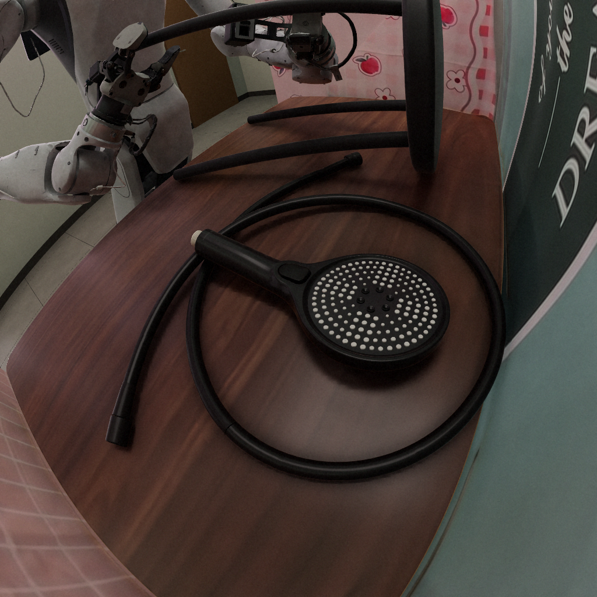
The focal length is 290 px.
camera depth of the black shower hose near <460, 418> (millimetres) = 180
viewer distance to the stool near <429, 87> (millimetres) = 202
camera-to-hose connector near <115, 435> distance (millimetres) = 204
